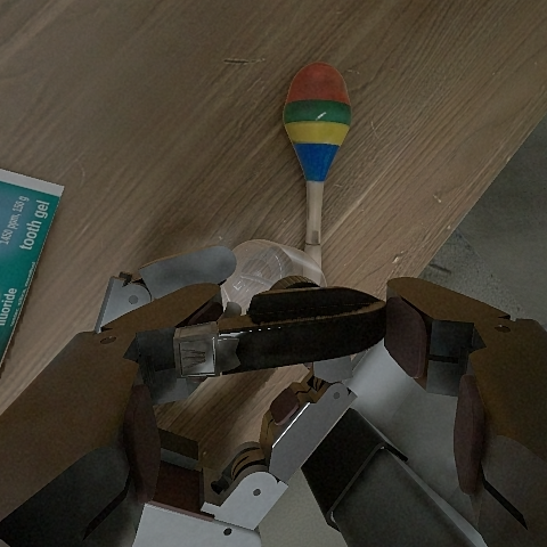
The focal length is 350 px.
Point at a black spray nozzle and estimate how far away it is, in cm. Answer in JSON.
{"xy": [274, 325], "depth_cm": 12.4}
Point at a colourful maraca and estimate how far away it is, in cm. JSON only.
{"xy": [319, 108], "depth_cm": 27.9}
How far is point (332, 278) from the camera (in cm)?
36.1
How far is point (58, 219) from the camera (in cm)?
28.1
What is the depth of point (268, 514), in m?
1.33
